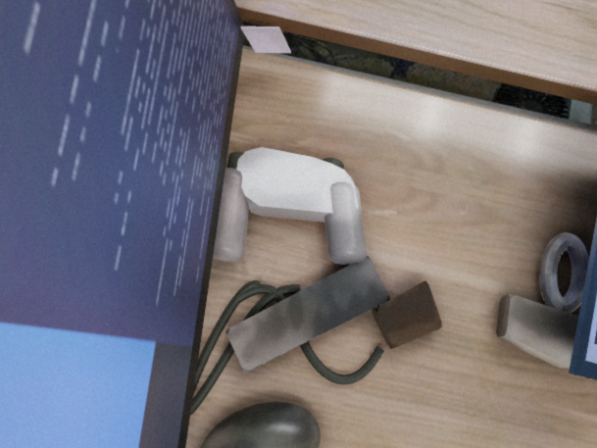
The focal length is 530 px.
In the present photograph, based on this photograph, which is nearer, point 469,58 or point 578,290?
point 578,290

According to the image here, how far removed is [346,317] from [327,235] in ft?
0.26

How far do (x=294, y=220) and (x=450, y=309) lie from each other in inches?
7.14

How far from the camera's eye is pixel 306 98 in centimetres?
57.6

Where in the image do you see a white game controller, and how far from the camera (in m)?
(327, 199), 0.510 m

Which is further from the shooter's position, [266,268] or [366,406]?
[266,268]

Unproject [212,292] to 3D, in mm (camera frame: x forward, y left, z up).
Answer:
(524, 85, -68)

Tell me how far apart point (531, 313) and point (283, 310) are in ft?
0.77

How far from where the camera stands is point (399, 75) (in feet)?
4.95

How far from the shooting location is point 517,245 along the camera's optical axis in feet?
1.75

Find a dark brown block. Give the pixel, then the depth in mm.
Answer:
(410, 320), 489 mm

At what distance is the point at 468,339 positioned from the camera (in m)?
0.51

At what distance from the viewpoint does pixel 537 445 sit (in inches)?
19.01

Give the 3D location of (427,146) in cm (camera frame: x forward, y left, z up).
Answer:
(56.1, -13.9, 8.3)

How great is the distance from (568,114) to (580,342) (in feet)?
3.85

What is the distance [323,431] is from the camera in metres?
0.49

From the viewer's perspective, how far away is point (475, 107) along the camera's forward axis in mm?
572

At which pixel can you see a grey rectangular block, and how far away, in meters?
(272, 323), 0.495 meters

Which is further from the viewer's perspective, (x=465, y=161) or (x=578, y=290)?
(x=465, y=161)

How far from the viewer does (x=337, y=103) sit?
575mm
